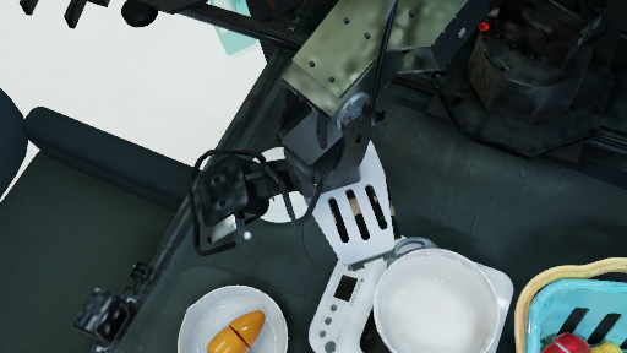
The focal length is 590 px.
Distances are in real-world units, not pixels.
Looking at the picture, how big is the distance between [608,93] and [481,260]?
258mm

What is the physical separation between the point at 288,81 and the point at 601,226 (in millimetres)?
469

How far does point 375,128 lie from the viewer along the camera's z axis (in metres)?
0.75

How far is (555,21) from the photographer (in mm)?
604

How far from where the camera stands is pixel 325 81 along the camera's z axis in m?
0.35

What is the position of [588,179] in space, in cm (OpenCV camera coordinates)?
(31.9, 0.4, 68.8)

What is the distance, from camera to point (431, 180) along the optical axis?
709 mm

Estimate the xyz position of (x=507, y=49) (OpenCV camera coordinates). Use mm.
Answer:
(217, -142, 664)

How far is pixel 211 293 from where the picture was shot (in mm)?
642

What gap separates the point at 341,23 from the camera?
0.35 meters

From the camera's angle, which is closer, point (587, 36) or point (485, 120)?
point (587, 36)

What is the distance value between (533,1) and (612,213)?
25.4 centimetres

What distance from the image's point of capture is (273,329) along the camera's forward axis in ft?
2.12

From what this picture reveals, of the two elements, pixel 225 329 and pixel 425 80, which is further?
pixel 425 80

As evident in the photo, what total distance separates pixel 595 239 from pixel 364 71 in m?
0.45

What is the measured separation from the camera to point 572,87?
0.66m

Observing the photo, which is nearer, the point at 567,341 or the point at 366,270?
the point at 567,341

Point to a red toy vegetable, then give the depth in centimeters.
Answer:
[565, 343], 56.2 centimeters
